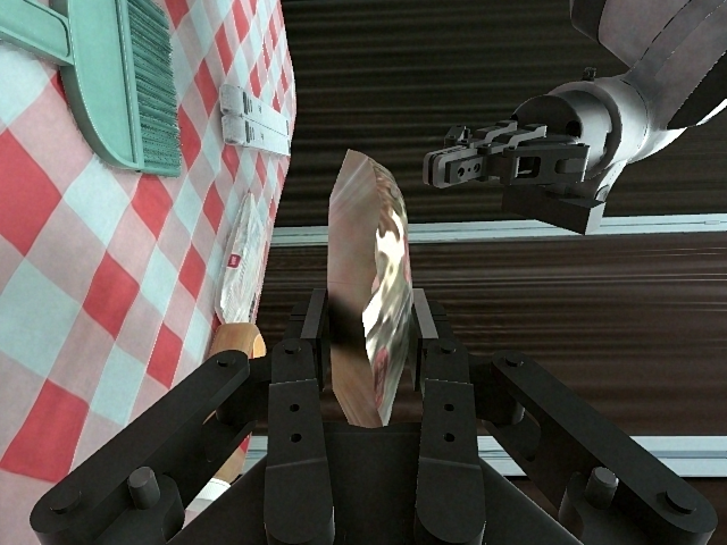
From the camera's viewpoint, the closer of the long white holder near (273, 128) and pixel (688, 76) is pixel (688, 76).
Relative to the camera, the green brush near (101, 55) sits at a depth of 23.7 cm.
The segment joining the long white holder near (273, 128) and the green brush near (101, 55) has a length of 35.5 cm.
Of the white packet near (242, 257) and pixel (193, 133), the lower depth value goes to pixel (193, 133).
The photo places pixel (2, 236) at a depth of 18.1 cm.
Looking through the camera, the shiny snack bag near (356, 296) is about 12.8 cm away.
